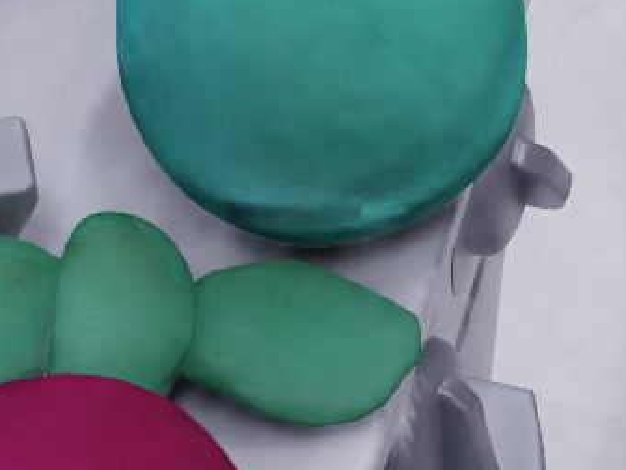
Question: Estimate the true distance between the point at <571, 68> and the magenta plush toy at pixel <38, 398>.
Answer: 790 millimetres

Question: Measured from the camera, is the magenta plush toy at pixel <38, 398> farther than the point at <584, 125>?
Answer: No

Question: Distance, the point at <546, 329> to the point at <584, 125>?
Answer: 151 millimetres

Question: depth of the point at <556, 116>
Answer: 945 millimetres

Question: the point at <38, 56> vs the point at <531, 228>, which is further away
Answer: The point at <531, 228>

